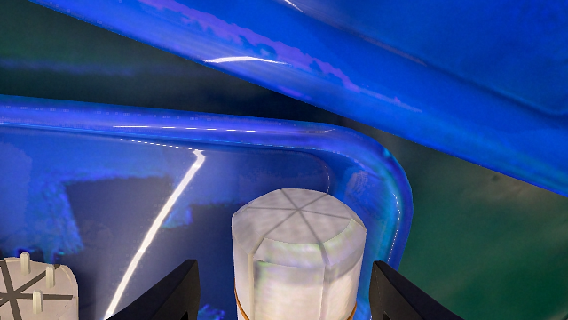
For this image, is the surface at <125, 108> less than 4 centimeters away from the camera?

No

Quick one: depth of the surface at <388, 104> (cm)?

Along the camera's viewing axis, the surface at <388, 104> is 9.7 centimeters out.

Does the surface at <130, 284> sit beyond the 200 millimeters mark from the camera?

No

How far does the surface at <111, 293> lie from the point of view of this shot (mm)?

Seen from the camera, the surface at <111, 293> lies at a depth of 152 millimeters.

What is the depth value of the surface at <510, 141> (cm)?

The surface at <510, 141> lies at roughly 10.4 centimeters from the camera.

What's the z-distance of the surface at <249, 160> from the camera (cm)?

The estimated depth of the surface at <249, 160> from the camera is 13.3 centimeters.

